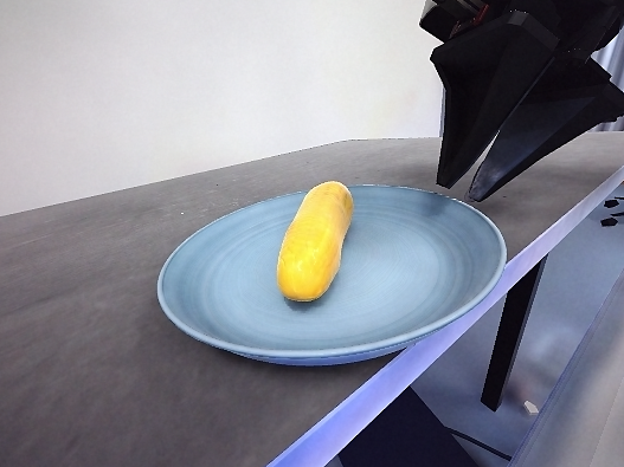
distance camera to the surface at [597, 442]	2.5 inches
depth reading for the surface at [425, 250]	6.3 inches
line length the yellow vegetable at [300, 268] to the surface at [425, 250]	3.8 inches
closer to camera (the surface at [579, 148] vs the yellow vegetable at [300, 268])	The yellow vegetable at [300, 268]
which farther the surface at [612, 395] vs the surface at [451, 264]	The surface at [451, 264]
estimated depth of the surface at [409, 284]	5.2 inches
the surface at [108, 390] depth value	4.1 inches
